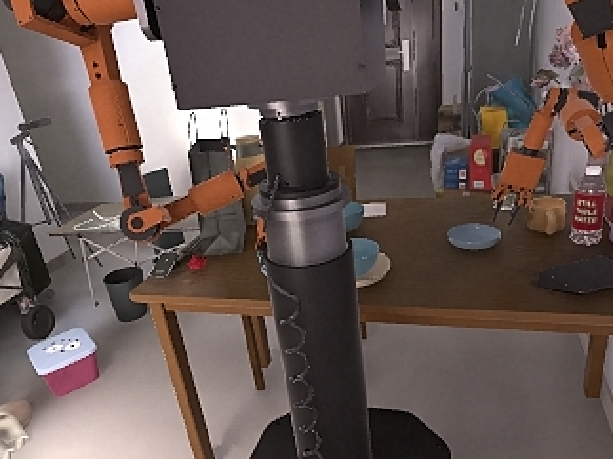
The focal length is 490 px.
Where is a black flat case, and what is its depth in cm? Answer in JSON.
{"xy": [562, 277], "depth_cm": 109.1}
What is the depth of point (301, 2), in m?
0.592
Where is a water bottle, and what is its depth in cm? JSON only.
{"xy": [591, 229], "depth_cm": 122.6}
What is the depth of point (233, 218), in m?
1.444
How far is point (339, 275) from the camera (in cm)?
79.5
